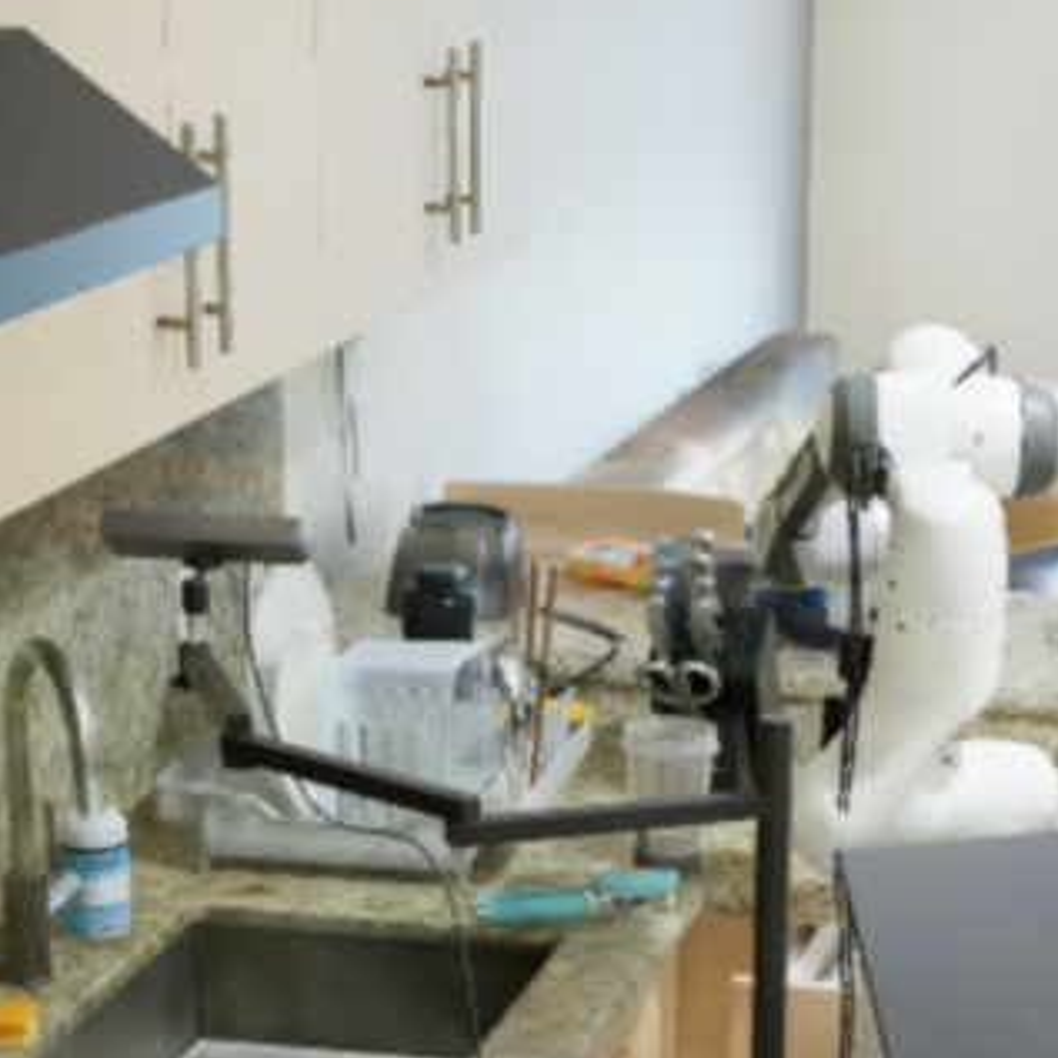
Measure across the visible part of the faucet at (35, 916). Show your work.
True size ≈ 11.1 cm
Edge pixels: (35, 874), (35, 987)
Apparent size = 987 - 874 = 113 px
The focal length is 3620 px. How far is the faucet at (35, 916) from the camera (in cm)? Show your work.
Distance from the camera = focal length * true size / apparent size = 3620 * 11.1 / 113 = 355.6 cm
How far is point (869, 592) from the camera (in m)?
3.590
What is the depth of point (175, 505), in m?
3.929
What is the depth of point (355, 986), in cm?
372.7
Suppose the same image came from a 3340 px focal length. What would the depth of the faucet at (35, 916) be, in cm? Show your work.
Distance from the camera = focal length * true size / apparent size = 3340 * 11.1 / 113 = 328.1 cm
